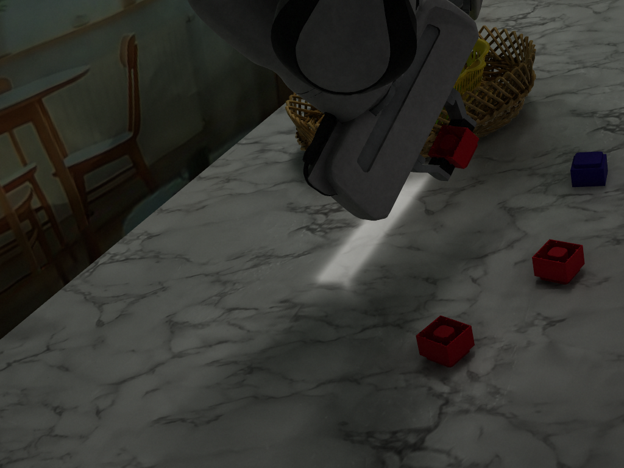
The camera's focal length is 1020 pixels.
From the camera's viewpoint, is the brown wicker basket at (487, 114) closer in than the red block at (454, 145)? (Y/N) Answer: N
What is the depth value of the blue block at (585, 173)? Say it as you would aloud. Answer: nine hundred ninety-five millimetres
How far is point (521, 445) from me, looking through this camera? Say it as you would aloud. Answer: seven hundred eight millimetres
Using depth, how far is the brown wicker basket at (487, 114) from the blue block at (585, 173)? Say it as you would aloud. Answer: one hundred sixty-three millimetres
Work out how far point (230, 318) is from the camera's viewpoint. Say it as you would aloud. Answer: nine hundred thirty-five millimetres
